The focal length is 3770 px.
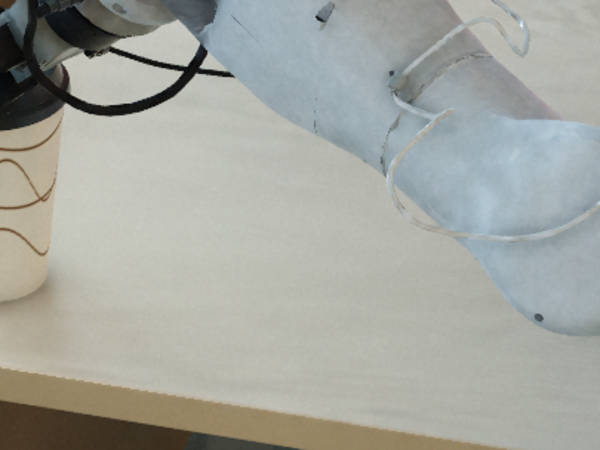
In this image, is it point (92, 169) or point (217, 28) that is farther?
point (92, 169)

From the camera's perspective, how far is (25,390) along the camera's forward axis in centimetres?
220.0

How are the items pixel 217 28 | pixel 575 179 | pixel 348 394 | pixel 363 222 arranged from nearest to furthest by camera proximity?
pixel 575 179 → pixel 217 28 → pixel 348 394 → pixel 363 222

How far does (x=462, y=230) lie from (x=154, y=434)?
4.692 feet

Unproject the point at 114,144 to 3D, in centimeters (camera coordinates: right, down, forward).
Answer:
(-11.8, -5.1, 240.3)

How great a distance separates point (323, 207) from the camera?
92.25 inches

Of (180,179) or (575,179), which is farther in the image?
(180,179)

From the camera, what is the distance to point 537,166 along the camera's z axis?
1.816 meters

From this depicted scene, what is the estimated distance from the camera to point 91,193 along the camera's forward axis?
235.4 cm

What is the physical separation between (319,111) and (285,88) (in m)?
0.026

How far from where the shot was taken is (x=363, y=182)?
2.368 metres

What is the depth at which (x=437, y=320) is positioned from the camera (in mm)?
2241

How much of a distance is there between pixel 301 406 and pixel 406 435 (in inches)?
2.54

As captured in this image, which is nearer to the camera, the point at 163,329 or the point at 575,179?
the point at 575,179

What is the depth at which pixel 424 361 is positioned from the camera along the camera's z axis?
7.233 feet

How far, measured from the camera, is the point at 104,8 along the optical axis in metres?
2.043

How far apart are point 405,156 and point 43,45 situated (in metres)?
0.293

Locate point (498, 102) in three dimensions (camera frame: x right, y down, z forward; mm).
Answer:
(98, -60, 1867)

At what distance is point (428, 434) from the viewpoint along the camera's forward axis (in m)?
2.145

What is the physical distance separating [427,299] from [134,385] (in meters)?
0.195

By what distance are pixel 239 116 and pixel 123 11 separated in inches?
15.84

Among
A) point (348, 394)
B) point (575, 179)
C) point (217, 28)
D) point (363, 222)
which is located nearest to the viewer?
point (575, 179)

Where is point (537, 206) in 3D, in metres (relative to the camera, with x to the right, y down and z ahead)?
(0.114, -0.009, 1.814)
